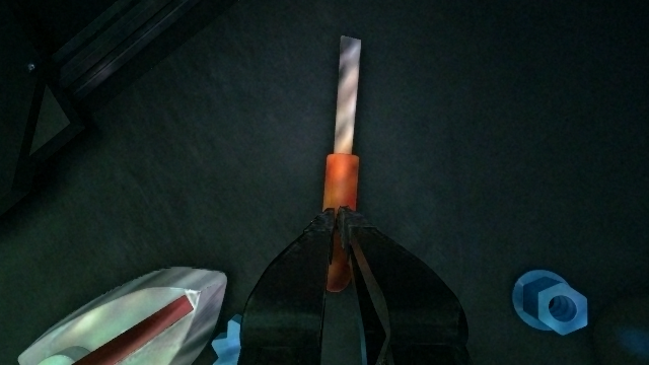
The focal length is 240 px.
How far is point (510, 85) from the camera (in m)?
0.153
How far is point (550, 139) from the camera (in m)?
0.148
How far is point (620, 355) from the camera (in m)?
0.121
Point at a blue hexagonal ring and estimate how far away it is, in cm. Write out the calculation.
Position in the image: (534, 288)
Edge pixels: (543, 330), (557, 274)
Span in pixels = sqrt((557 - 543)^2 + (330 - 274)^2) = 58 px
Actual span ≈ 3.2 cm
Distance = focal length * actual span / span in pixels = 240 * 3.2 / 58 = 13.2 cm
